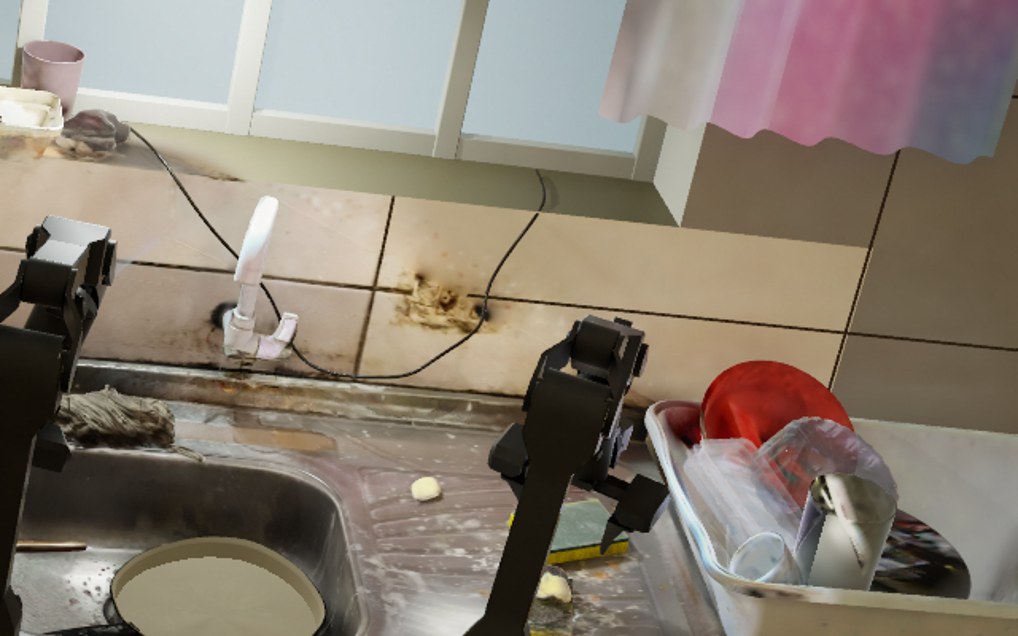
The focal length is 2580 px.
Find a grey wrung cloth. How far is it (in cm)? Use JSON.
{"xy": [99, 422], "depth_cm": 280.3}
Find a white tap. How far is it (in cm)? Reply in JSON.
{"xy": [237, 337], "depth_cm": 282.6}
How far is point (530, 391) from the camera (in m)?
2.327
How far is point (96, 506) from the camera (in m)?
2.841
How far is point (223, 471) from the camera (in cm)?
285.0
